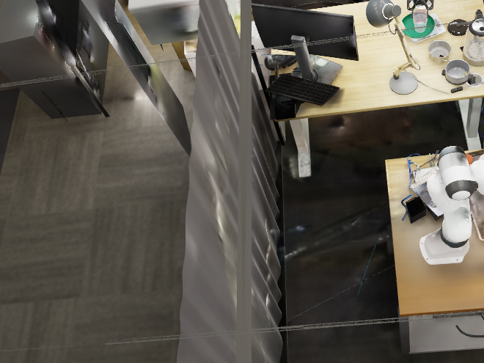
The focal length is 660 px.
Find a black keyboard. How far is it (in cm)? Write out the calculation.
Pixel: (320, 92)
Endpoints: (273, 82), (331, 96)
Apparent size = √((331 - 273)² + (96 - 82)²) = 60 px
Real size ≈ 31.8 cm
Distance = focal length × real size / apparent size = 660 × 31.8 / 60 = 349.8 cm
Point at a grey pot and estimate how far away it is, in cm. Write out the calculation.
Pixel: (455, 71)
Endpoints: (445, 77), (469, 66)
Apparent size = √((469 - 445)² + (77 - 66)²) = 26 px
Real size ≈ 13.7 cm
Distance = focal length × real size / apparent size = 660 × 13.7 / 26 = 347.8 cm
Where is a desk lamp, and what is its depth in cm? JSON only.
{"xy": [402, 85], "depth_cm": 347.3}
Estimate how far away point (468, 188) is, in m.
2.441
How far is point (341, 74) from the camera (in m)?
3.595
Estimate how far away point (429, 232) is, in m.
3.118
